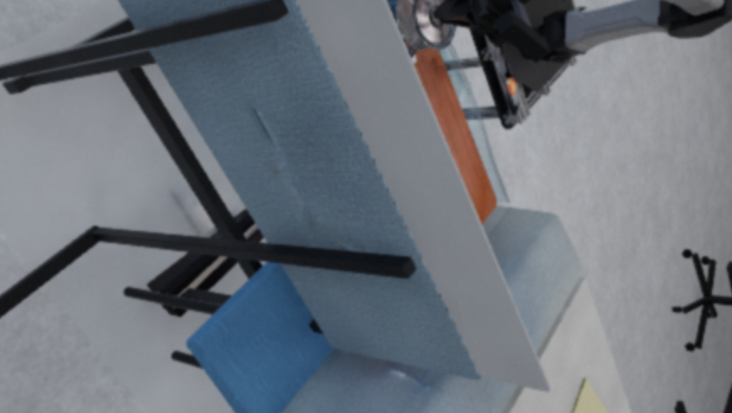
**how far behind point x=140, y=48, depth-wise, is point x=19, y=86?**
The depth of point x=19, y=86 minus the depth of point x=140, y=48 comes out to 16.6 in.

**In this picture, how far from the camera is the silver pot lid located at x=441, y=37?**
Looking through the camera, the silver pot lid located at x=441, y=37 is about 41.6 in away.

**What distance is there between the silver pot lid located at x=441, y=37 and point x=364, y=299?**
distance from the silver pot lid located at x=441, y=37 to point x=364, y=299 is roughly 16.4 in

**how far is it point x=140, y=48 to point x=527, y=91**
The distance from point x=140, y=48 to point x=527, y=91 is 29.4 in.

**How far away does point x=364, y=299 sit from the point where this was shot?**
Relative to the camera, point x=364, y=299 sits at a depth of 41.7 in.

